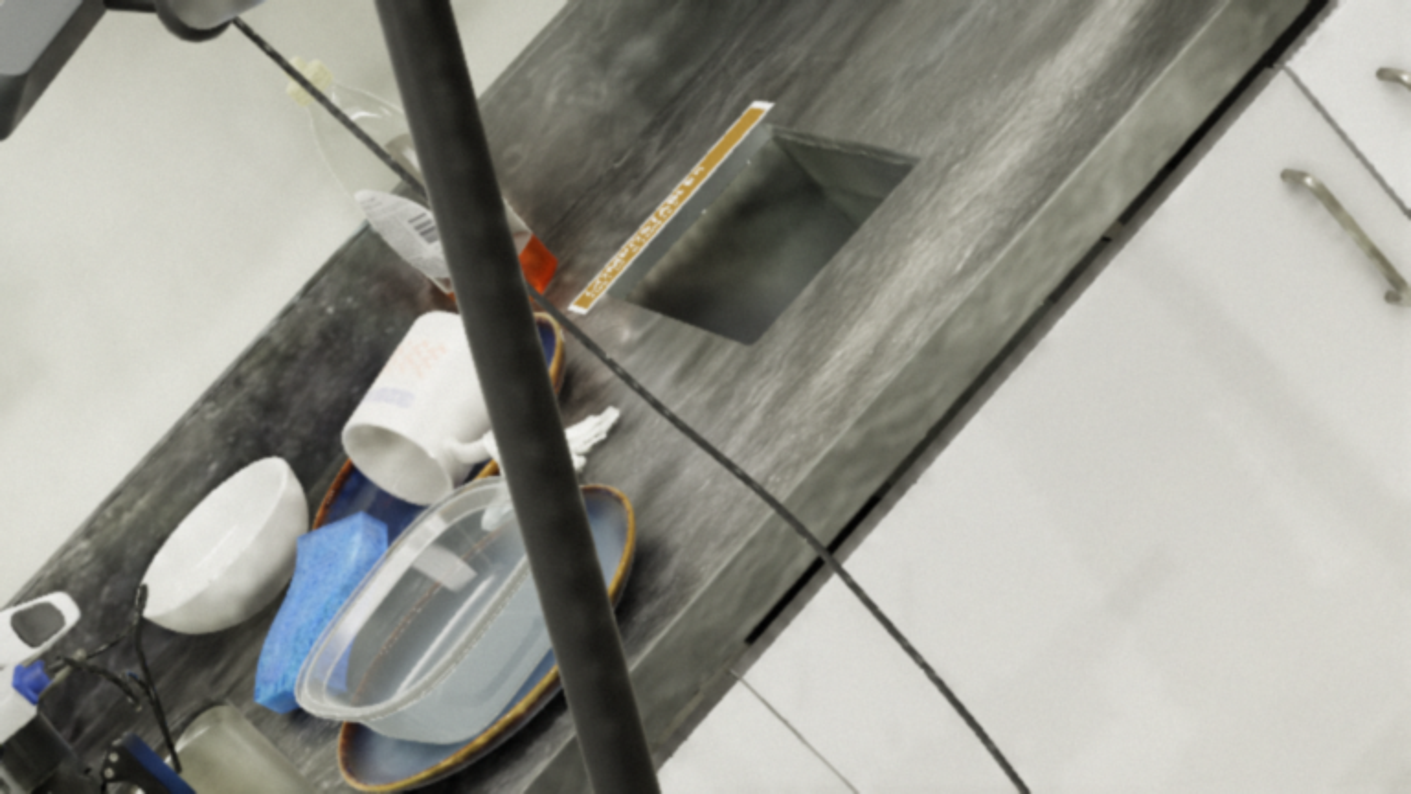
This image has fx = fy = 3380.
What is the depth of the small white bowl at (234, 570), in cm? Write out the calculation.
Real span ≈ 12.8 cm
Opposite edges: (161, 625), (301, 486)
Apparent span = √((301 − 161)² + (625 − 486)²) = 197 px
Depth = focal length × real span / apparent span = 3380 × 12.8 / 197 = 219.6 cm
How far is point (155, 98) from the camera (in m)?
2.277
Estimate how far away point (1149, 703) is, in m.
1.921
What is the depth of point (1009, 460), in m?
1.863
